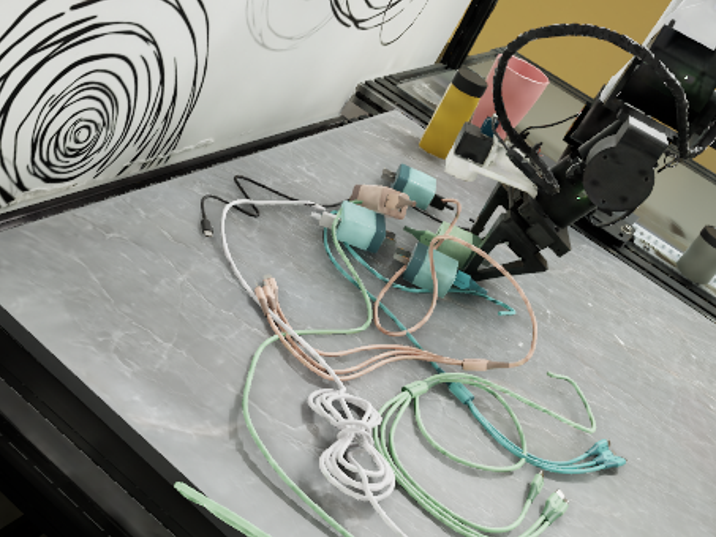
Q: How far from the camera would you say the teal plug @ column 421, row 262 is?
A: Approx. 0.780 m.
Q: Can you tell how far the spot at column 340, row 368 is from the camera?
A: Approx. 0.649 m.
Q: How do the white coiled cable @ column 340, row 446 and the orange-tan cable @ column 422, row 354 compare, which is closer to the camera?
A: The white coiled cable.
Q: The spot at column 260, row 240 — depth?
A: Approx. 0.741 m.
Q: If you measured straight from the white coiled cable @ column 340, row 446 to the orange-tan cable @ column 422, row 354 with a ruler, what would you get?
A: Approx. 0.166 m.
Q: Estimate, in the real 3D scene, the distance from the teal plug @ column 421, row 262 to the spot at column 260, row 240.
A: Approx. 0.155 m.
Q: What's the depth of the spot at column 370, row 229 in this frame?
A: Approx. 0.790 m.
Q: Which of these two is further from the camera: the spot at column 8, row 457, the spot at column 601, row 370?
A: The spot at column 601, row 370.
